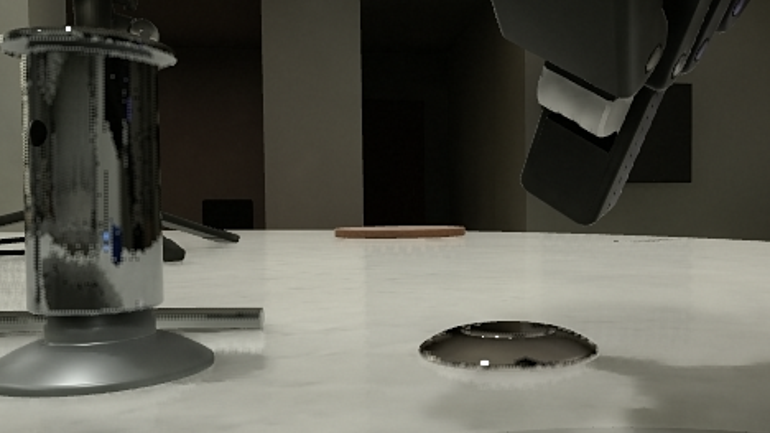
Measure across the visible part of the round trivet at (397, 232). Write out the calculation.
Actual size ~ 16.8 cm
Opposite edges: (334, 232), (465, 232)
Size in pixels = 465 - 334 = 131 px
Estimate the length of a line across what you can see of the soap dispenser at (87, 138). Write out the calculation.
Actual size ~ 6.3 cm
Opposite edges: (87, 26), (87, 315)
Size in pixels = 315 - 26 = 289 px
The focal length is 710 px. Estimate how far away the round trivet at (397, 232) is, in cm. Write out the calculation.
Depth = focal length * actual size / size in pixels = 710 * 16.8 / 131 = 91.1 cm
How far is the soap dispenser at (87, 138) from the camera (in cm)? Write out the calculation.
Depth = focal length * actual size / size in pixels = 710 * 6.3 / 289 = 15.5 cm
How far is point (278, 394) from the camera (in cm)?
15.0
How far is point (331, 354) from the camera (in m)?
0.19
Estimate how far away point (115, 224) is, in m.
0.16
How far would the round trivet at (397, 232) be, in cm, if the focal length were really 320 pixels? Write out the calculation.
Depth = focal length * actual size / size in pixels = 320 * 16.8 / 131 = 41.0 cm
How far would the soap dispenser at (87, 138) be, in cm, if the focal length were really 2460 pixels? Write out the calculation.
Depth = focal length * actual size / size in pixels = 2460 * 6.3 / 289 = 53.6 cm
